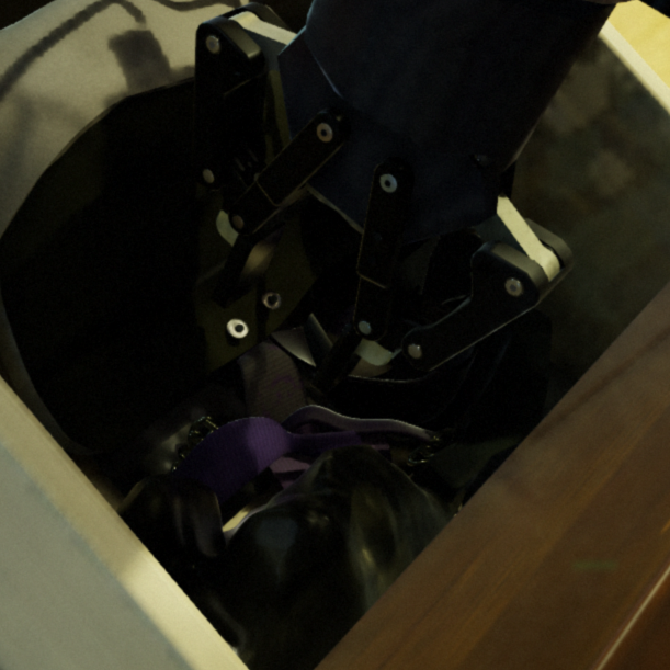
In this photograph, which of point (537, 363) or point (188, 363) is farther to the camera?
point (537, 363)

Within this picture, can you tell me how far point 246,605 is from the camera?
35.9cm

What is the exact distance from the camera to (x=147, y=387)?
1.333 ft

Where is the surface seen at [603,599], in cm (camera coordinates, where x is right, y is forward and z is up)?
(3.8, 15.6, -3.7)

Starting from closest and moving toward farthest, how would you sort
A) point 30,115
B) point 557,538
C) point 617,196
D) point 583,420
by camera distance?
point 557,538, point 583,420, point 30,115, point 617,196

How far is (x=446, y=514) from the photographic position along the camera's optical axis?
1.496 ft

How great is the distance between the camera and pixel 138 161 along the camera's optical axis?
15.81 inches

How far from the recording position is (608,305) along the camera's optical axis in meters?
0.504

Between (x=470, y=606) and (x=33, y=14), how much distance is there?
295 mm

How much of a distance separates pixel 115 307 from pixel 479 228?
13.6 centimetres

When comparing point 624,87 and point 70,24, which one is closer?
point 70,24

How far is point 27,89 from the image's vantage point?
377mm

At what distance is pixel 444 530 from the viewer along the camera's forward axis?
27.9 centimetres

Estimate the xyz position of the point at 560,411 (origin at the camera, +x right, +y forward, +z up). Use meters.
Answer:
(0.061, 0.301, -0.021)

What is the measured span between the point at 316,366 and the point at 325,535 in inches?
5.29

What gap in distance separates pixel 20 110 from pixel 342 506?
17.5cm

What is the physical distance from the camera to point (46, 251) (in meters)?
0.382

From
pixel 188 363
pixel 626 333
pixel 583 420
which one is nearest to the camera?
pixel 583 420

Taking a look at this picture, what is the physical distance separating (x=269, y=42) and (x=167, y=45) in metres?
0.082

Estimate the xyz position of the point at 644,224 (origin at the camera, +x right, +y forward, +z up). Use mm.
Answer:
(130, 468, 46)

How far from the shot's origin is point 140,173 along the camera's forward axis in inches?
15.86

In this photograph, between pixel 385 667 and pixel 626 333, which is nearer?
pixel 385 667

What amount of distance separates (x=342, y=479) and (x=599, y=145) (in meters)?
0.181
